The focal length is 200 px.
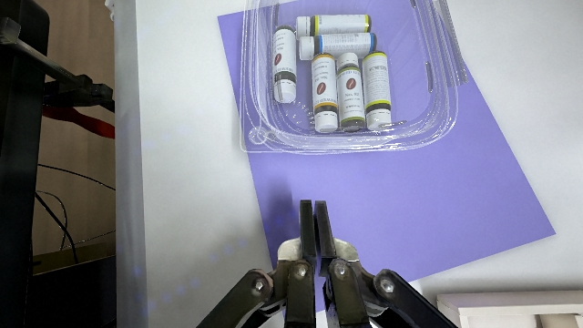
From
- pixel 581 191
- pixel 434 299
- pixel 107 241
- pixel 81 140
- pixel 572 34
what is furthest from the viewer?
pixel 81 140

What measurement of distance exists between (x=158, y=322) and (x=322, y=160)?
0.660ft

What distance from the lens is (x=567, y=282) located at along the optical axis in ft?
0.57

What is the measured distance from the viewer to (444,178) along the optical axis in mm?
193

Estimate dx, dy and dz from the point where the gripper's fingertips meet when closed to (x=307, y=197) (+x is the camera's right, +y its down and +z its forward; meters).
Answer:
(0.002, 0.002, 0.059)

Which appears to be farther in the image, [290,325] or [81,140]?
[81,140]

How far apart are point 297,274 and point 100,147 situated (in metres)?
1.27

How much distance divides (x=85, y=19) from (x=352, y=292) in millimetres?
1815

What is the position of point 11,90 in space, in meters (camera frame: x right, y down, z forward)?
(-0.257, -0.067, 0.181)

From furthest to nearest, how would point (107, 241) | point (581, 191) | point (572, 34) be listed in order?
point (107, 241) → point (572, 34) → point (581, 191)

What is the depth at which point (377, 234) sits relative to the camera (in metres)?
0.18

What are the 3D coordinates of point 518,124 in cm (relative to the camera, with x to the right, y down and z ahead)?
(24.1, -4.2, 20.9)

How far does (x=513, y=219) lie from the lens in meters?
0.18

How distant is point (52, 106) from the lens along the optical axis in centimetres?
24.9

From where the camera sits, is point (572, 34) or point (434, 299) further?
point (572, 34)

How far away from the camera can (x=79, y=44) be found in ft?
3.56

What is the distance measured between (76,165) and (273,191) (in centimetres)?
124.6

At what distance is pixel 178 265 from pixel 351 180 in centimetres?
17.7

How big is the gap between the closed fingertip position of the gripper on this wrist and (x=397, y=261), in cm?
11.0

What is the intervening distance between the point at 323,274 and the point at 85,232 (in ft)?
3.99

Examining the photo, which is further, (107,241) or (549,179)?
(107,241)

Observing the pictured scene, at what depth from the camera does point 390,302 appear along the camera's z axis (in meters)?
0.08

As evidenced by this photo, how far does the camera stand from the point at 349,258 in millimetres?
96

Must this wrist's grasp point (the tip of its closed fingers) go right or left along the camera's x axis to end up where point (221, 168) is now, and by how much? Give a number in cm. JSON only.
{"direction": "left", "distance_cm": 8.2}

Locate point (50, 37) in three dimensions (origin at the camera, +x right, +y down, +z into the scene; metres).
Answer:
(-1.337, -0.700, 1.094)

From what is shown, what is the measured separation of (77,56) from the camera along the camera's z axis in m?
1.07

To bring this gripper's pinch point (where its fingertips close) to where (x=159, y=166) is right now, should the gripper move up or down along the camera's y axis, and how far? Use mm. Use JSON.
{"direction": "up", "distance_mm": 28}
